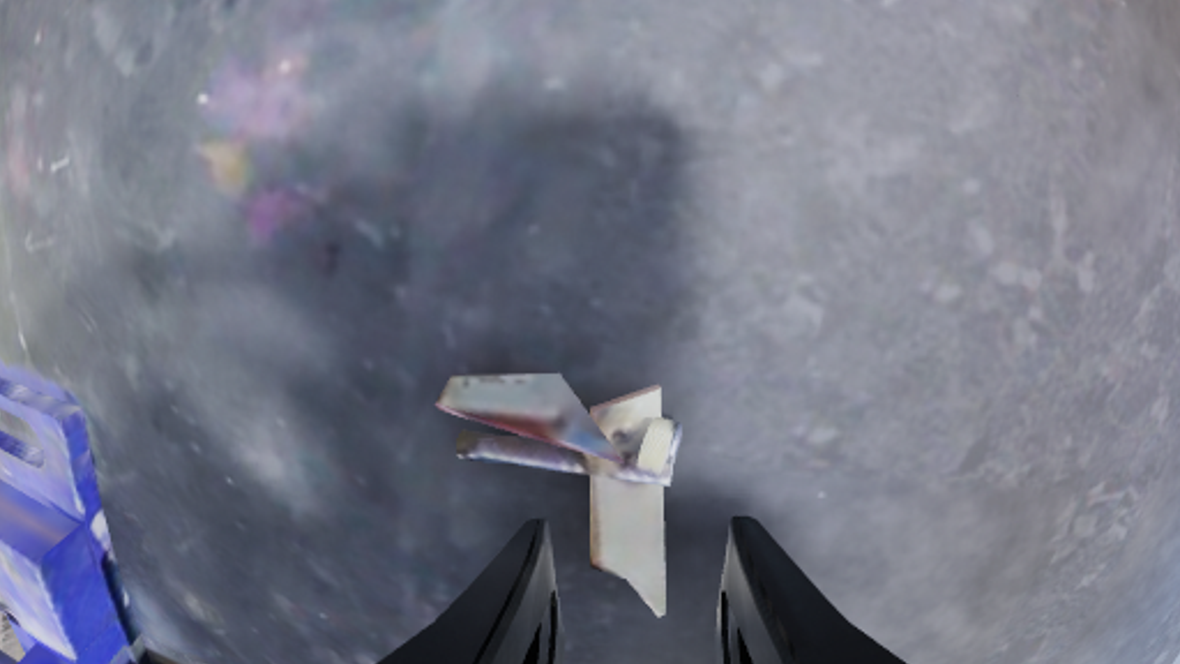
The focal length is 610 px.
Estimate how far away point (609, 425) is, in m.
0.093
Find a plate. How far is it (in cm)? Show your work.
Location: (494, 400)
Endpoints: (528, 437), (547, 373)
Size in pixels = sqrt((547 - 528)^2 + (437 - 373)^2) = 67 px
Real size: about 1.0 cm
Distance = focal length * real size / size in pixels = 610 * 1.0 / 67 = 9.1 cm
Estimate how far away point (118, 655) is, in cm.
11.3
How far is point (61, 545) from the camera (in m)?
0.096
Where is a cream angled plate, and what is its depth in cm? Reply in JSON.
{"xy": [625, 556], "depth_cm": 10.1}
